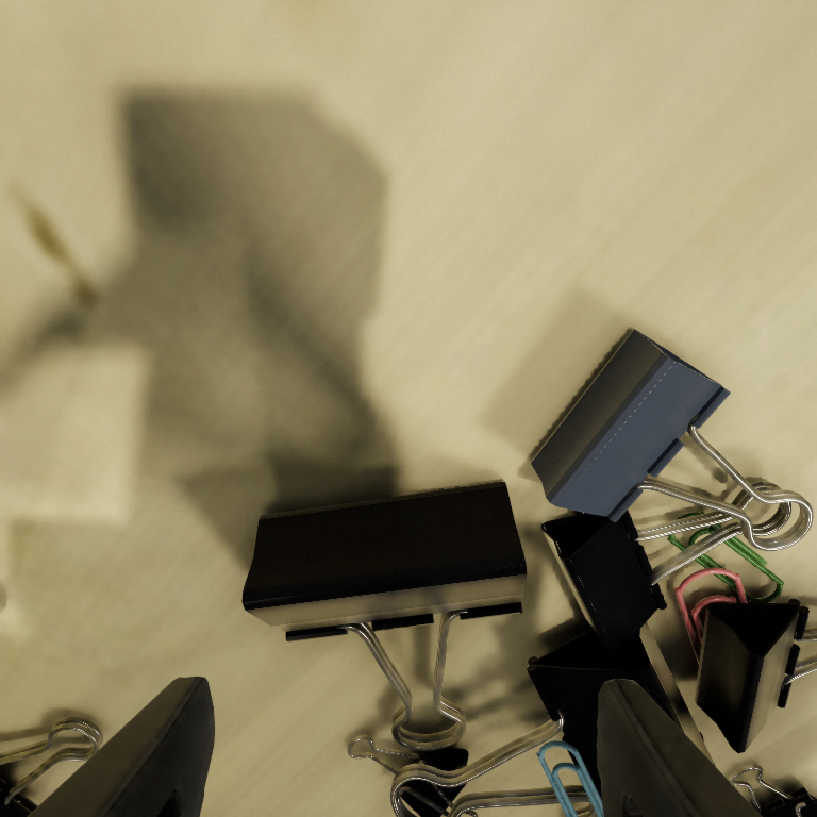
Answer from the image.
Q1. The medium black binder clip at (624, 585), relative to the gripper: left side or right side?
A1. right

Q2. How far left or right of the fingertips is the blue paper clip at (592, 797)?
A2. right: 42 mm

Q3. Along the gripper's pointing direction, would the blue paper clip at (592, 797) lie beyond a 30 mm advance?
A3. no

Q4. Which vertical adjustment, up or down in the camera picture, aims the jaws straight at the blue paper clip at (592, 797)?
A4. down

Q5. With respect to the gripper, is the small black binder clip at (800, 804) located on the left or on the right?
A5. right

Q6. Determine the lateral and vertical displacement of the end effector required to align it with the point at (195, 149) in the tool frame.
A6. left: 34 mm, then up: 81 mm

Q7. How far apart are the fingertips and the large black binder clip at (451, 573)?
A7. 22 mm

Q8. Given the gripper's current pointing direction, how far ahead of the fingertips is the medium black binder clip at (624, 585)?
A8. 28 mm

